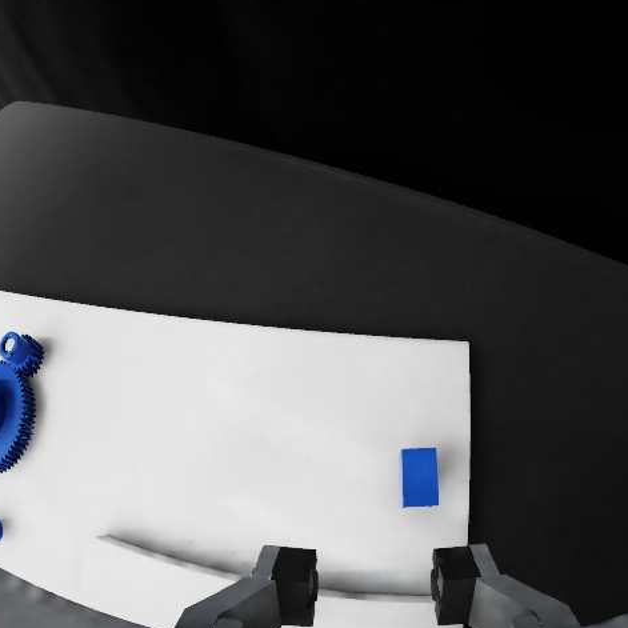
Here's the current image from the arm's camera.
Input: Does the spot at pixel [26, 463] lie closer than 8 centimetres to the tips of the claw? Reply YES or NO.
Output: NO.
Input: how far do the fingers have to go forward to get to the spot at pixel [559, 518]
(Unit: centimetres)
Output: 4.6 centimetres.
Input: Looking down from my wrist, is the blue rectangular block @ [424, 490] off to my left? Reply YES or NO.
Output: NO.
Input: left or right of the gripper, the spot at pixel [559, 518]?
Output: Right.
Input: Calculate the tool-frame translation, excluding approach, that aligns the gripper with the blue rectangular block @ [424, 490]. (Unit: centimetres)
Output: 1.7 centimetres to the right and 1.0 centimetres up.
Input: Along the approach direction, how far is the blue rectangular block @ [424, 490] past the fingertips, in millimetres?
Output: 28 millimetres.
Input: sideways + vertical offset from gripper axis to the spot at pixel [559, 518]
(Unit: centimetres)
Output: 8.0 centimetres to the right and 2.2 centimetres down.
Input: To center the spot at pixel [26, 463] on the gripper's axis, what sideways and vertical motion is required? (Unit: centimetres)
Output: 17.2 centimetres to the left and 1.2 centimetres down.
